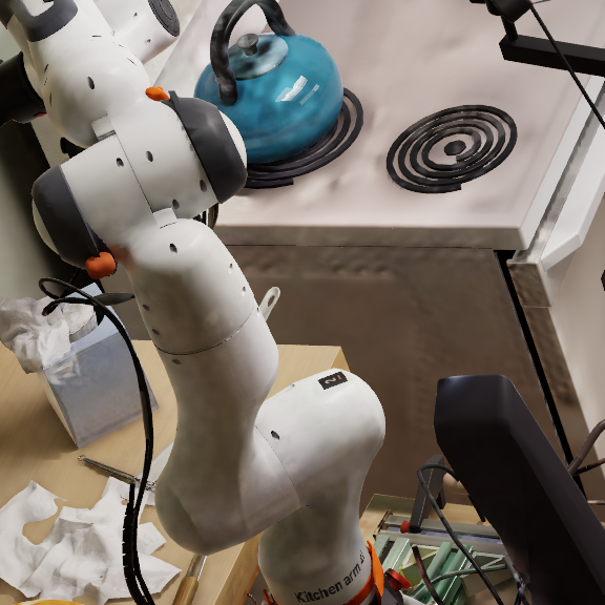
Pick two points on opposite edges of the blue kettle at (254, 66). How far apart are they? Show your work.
True size ≈ 20.7 cm
Endpoints: (217, 21), (317, 142)
Size in pixels = √((317 − 217)² + (142 − 21)²) = 157 px
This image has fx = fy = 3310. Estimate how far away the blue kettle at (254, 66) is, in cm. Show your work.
Distance = focal length × true size ÷ size in pixels = 3310 × 20.7 ÷ 157 = 436.4 cm
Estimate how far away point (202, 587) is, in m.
3.748
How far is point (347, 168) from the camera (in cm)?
425.0
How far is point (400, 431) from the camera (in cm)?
438.6
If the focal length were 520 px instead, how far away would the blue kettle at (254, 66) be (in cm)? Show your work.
Distance = focal length × true size ÷ size in pixels = 520 × 20.7 ÷ 157 = 68.6 cm
